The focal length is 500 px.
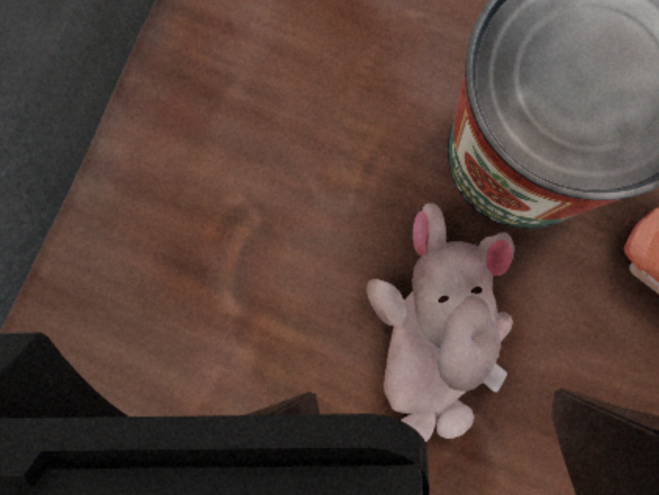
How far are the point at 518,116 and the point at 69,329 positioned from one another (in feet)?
0.635

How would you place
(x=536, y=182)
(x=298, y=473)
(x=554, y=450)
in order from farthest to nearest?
(x=554, y=450), (x=536, y=182), (x=298, y=473)

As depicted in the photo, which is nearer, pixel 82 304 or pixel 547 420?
pixel 547 420

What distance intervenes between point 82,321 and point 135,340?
0.023m

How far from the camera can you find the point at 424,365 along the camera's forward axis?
0.182m

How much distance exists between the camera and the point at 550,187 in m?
0.109

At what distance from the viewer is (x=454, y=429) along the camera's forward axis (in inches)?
7.00

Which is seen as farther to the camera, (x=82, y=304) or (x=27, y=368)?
(x=82, y=304)

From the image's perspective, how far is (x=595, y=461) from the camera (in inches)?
4.45

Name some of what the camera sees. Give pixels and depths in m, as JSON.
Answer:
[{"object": "pink pig plush", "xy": [431, 351], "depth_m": 0.182}]

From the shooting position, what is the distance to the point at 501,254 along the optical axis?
0.559ft

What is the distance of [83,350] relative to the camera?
0.221m

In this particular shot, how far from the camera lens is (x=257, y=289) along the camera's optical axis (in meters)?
0.207

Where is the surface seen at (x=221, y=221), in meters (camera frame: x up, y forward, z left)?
(0.011, 0.211, 0.042)

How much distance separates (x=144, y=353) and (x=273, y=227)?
7.0 cm

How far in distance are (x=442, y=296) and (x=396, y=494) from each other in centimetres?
13.2

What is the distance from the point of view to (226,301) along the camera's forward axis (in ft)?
0.687

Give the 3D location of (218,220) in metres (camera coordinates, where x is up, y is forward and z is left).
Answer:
(0.012, 0.212, 0.043)
